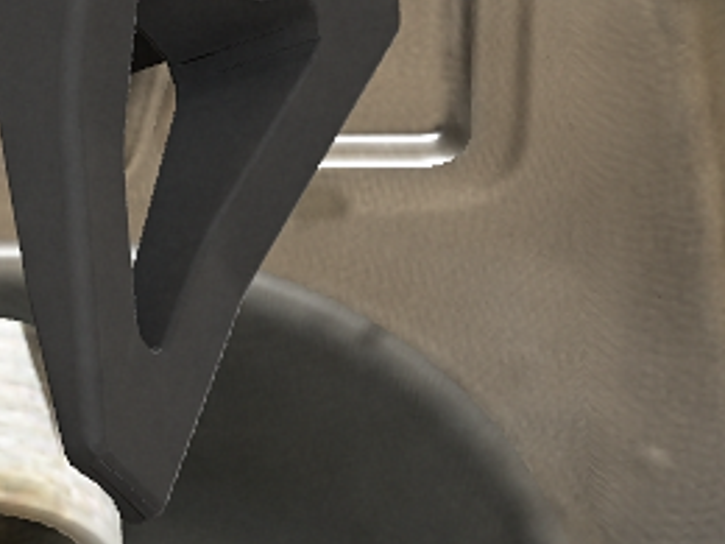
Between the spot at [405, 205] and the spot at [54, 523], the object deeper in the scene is the spot at [405, 205].
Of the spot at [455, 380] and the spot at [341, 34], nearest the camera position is the spot at [341, 34].
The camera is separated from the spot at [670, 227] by seventy-nine centimetres.
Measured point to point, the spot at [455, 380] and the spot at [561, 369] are two centimetres apart.
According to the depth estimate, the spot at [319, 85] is forty-eight centimetres from the camera.
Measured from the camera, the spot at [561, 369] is seventy-seven centimetres away.
